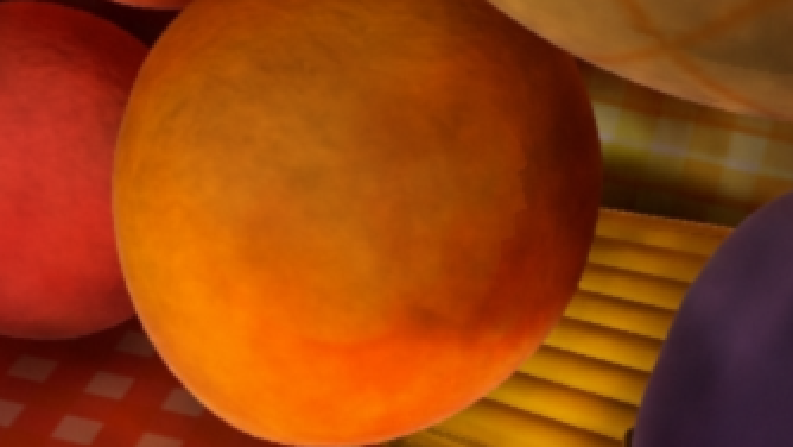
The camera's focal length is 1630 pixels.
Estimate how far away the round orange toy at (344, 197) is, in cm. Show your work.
Real span ≈ 5.3 cm
Endpoints: (149, 50), (540, 344)
Apparent span = √((540 − 149)² + (344 − 50)²) = 489 px
Distance = focal length × real span ÷ apparent span = 1630 × 5.3 ÷ 489 = 17.7 cm
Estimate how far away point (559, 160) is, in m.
0.17
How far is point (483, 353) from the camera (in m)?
0.18
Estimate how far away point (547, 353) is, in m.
0.21
